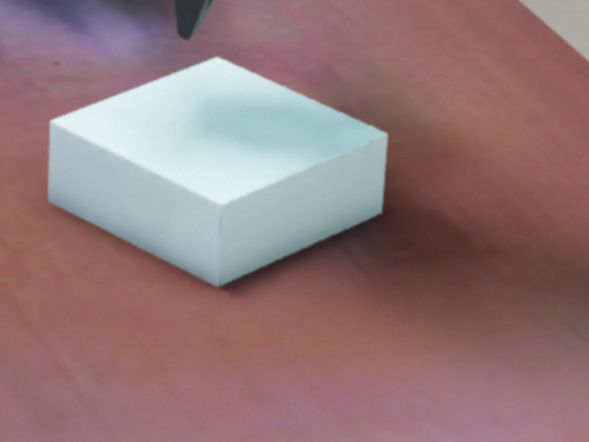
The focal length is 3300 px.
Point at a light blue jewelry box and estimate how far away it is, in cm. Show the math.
Pixel: (219, 174)
Edge pixels: (79, 109), (345, 229)
Span in pixels = sqrt((345 - 79)**2 + (229 - 109)**2) = 292 px
Physical span ~ 11.3 cm
Depth = focal length * physical span / span in pixels = 3300 * 11.3 / 292 = 127.7 cm
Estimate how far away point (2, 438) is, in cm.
112.5
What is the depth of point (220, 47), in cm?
142.7
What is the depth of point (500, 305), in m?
1.23
